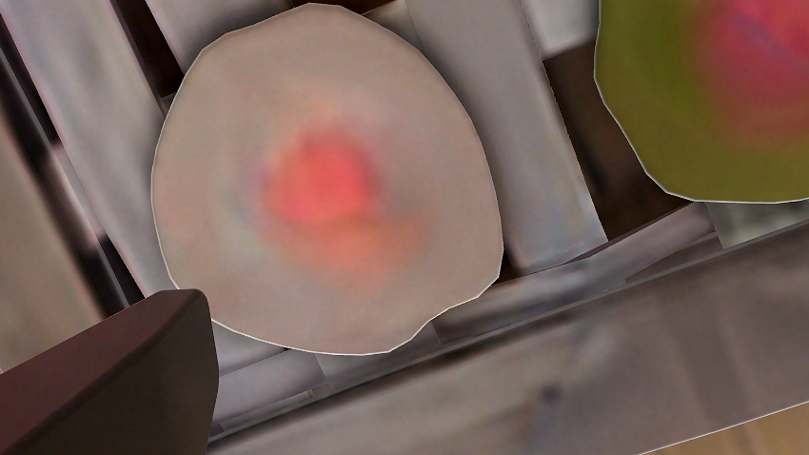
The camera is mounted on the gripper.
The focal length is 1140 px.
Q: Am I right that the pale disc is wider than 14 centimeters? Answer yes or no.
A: No
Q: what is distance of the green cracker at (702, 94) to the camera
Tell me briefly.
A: The camera sees the green cracker at (702, 94) at a depth of 19.7 centimeters.
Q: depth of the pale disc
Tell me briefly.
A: Relative to the camera, the pale disc sits at a depth of 20.6 centimeters.
